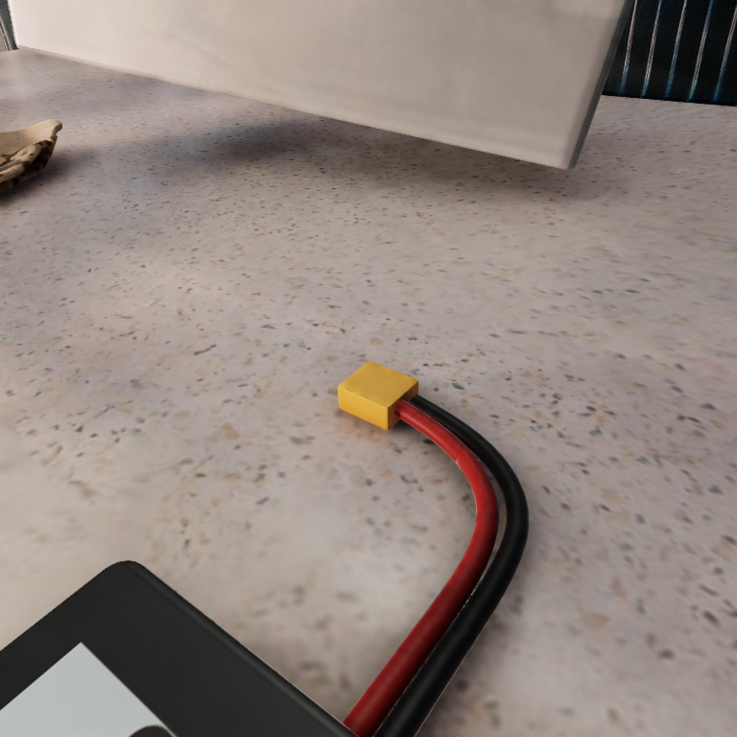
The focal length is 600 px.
<question>What's the z-distance of the black battery pack near column 429, row 639 from the camera (inches)? Just the number.</question>
<answer>4.0</answer>
<question>What's the z-distance of the point at column 719, row 624 from the camera (inches)? Just the number.</question>
<answer>4.6</answer>
<question>What's the z-distance of the argyle sock near column 18, row 154 from the camera (inches)? Just the number.</question>
<answer>14.2</answer>
<question>What's the z-distance of the point at column 681, row 701 from the camera (inches)? Just the number.</question>
<answer>4.1</answer>
<question>What's the z-distance of the point at column 643, row 721 from the camera (inches)? Just the number.</question>
<answer>4.1</answer>
<question>What's the z-distance of the point at column 141, row 713 from the camera (inches)? Just the number.</question>
<answer>3.2</answer>
<question>From the point at column 643, row 721, how far is the black battery pack near column 429, row 639 (inches)? Just the number.</question>
<answer>1.6</answer>
